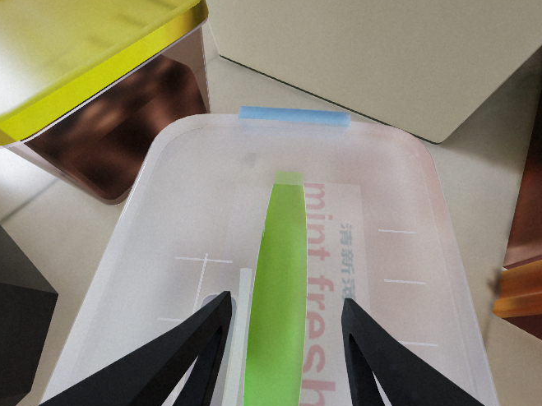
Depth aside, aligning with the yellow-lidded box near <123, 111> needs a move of 0.19 m to the left and 0.08 m up.
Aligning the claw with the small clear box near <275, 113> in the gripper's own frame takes 0.01 m to the left and 0.08 m up.
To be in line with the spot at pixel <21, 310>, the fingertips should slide 0.25 m to the left.
